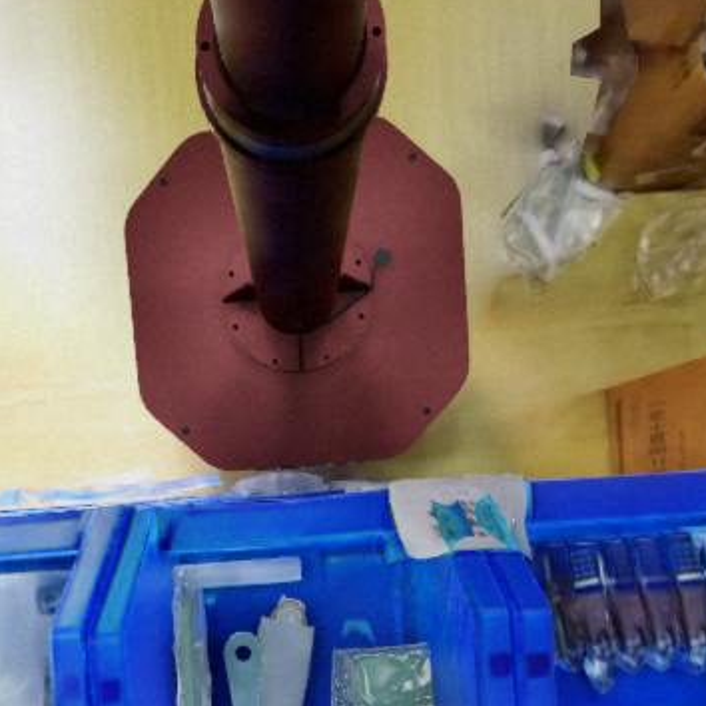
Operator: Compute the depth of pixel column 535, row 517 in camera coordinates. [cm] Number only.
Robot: 18.8
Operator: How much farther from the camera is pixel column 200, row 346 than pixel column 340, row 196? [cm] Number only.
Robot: 33.4
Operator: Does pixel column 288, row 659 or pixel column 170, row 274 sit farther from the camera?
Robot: pixel column 170, row 274
